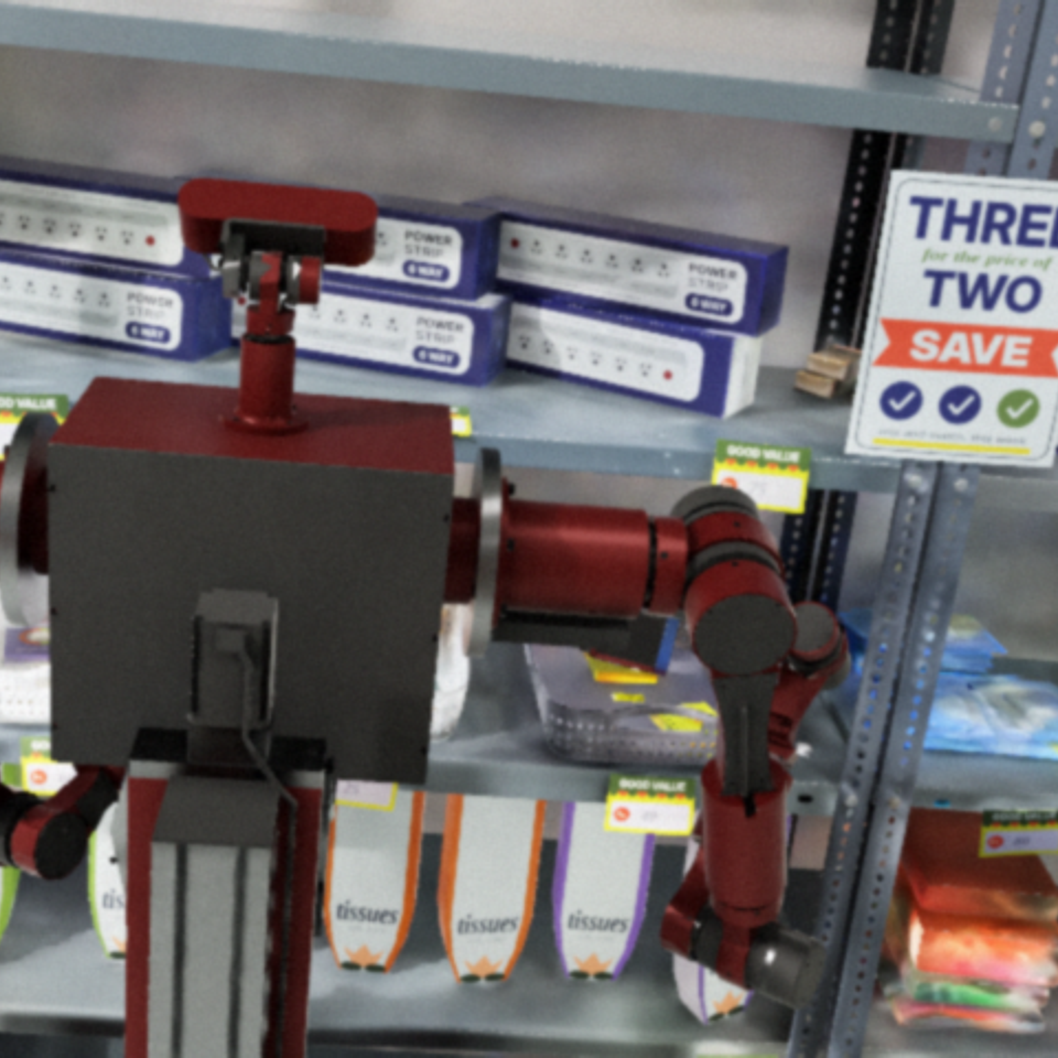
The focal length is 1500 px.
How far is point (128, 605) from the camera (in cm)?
116.1
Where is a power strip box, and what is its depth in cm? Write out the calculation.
Location: (102, 228)
Endpoints: (58, 257), (71, 165)
Apparent size = √((71 − 58)² + (257 − 165)²) = 93 px
Physical size ≈ 10.9 cm
Depth = focal length × physical size ÷ apparent size = 1500 × 10.9 ÷ 93 = 175.8 cm
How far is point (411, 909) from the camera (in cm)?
186.7
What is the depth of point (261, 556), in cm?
115.0
